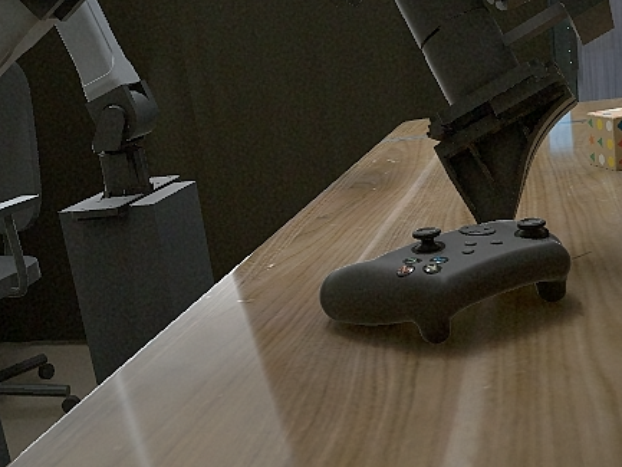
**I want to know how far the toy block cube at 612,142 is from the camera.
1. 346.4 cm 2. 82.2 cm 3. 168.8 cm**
2

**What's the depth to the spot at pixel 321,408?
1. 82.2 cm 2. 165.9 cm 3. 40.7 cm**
3

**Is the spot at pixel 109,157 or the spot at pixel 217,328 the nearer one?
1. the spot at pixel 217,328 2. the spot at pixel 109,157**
1

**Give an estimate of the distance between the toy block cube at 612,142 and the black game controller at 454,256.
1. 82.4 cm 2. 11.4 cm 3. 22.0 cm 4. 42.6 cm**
4

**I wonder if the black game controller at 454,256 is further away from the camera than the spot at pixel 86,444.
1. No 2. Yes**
2

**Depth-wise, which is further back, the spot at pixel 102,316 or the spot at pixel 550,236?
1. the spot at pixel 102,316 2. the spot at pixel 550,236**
1

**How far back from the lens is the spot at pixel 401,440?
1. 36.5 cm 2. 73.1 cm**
1

